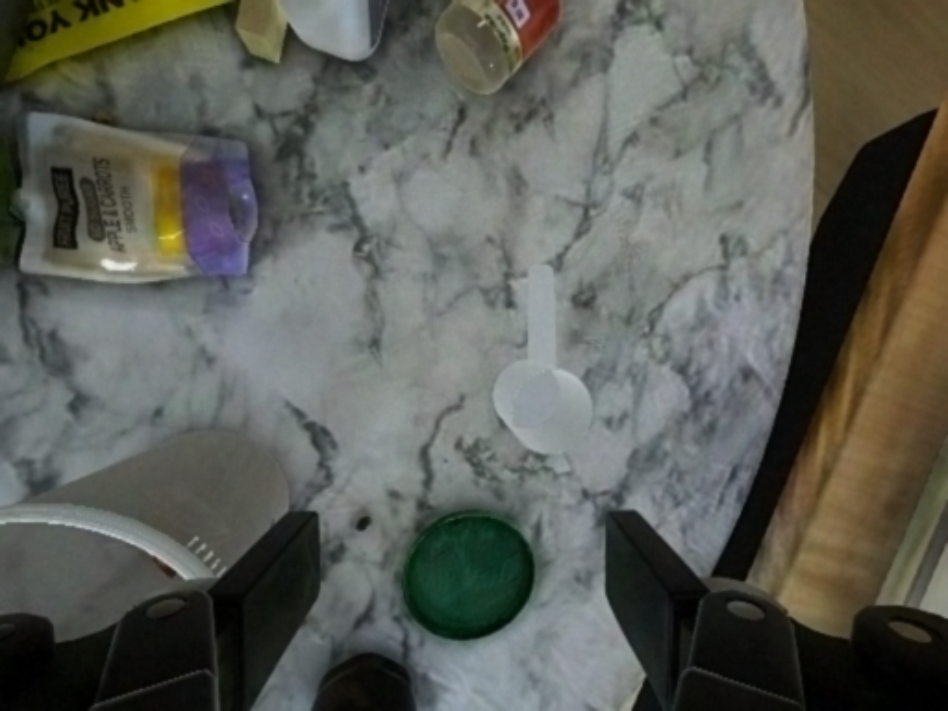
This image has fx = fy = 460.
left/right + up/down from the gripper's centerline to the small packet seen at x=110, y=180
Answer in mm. That's 171 millimetres left and 124 millimetres up.
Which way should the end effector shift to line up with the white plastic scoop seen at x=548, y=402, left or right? Should be right.
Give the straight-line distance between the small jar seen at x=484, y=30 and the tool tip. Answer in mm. I estimate 228 millimetres.
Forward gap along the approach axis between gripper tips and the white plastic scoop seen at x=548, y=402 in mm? Looks like 178 millimetres.
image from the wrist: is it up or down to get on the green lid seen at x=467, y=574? Go down to aim at the green lid seen at x=467, y=574.
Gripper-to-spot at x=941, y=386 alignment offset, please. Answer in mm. 294 millimetres right and 17 millimetres up in the gripper's own frame.
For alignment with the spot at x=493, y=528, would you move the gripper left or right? It's right for the spot at x=493, y=528.
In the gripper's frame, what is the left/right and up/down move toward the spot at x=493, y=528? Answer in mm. The sideways and vertical offset from the gripper's axis to the spot at x=493, y=528 is 15 millimetres right and 77 millimetres down.
